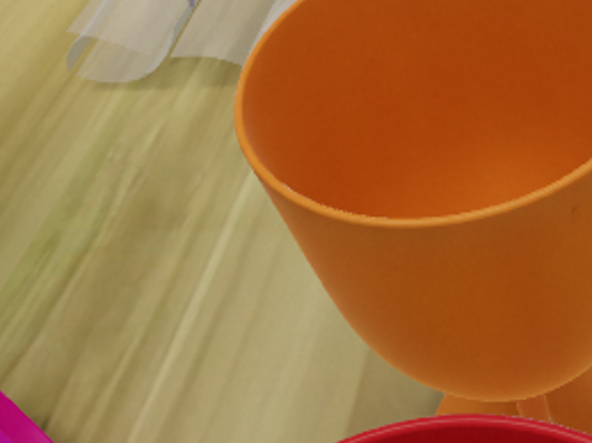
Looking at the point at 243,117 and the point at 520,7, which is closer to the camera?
the point at 243,117

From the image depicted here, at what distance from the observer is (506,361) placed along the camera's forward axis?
161 mm

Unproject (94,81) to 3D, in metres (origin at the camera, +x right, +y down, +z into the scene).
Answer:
(-0.110, -0.079, 0.492)

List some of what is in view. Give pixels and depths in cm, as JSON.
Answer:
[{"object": "orange wine glass", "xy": [510, 195], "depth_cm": 22.4}]

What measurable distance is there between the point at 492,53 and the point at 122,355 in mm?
218

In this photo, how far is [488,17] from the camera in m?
0.190

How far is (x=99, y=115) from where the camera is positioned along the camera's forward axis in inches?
18.48

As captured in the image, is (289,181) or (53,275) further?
(53,275)

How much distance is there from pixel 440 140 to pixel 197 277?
17.8 centimetres

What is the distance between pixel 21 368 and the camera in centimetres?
37.1

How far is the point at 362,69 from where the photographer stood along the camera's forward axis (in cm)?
19.7

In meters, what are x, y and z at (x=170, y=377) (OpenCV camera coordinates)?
(-0.047, 0.060, 0.343)

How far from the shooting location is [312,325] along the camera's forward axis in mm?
336

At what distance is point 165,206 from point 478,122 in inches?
8.67

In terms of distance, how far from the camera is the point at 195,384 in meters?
0.337

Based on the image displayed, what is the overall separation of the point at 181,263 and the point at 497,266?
257 millimetres

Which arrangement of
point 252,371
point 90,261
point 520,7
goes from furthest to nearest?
point 90,261
point 252,371
point 520,7

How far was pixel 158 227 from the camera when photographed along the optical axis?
0.399 meters
